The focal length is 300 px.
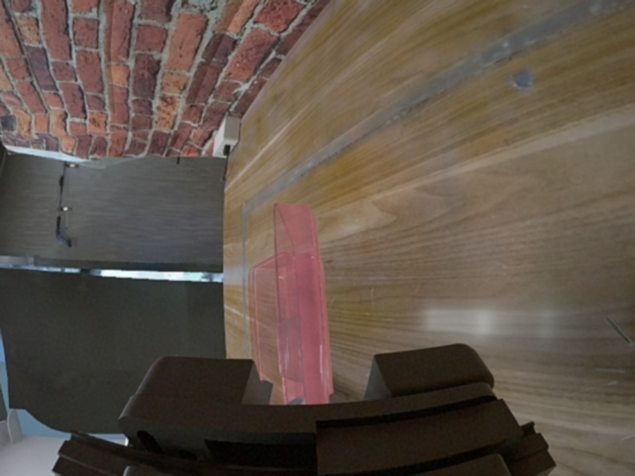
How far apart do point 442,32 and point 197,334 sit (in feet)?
6.596

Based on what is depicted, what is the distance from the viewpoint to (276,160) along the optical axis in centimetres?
51.9

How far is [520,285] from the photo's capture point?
0.525 feet

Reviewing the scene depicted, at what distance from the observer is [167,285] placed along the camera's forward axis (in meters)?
1.756

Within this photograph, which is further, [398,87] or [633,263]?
[398,87]

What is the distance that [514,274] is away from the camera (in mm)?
165

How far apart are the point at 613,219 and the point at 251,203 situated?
0.608 meters

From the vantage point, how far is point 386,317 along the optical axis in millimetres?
269

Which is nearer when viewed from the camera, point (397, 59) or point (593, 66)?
point (593, 66)

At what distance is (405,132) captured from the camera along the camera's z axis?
254mm

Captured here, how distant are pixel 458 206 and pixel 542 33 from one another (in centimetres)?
14.7

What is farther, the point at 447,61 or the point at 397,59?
the point at 397,59

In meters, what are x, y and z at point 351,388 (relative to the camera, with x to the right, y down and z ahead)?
(0.038, 0.168, 0.307)

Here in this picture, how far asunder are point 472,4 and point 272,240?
448mm

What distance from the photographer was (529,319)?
15.2cm

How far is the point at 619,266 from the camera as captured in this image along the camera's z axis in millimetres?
103

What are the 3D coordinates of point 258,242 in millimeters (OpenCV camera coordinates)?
(-115, 9, 582)
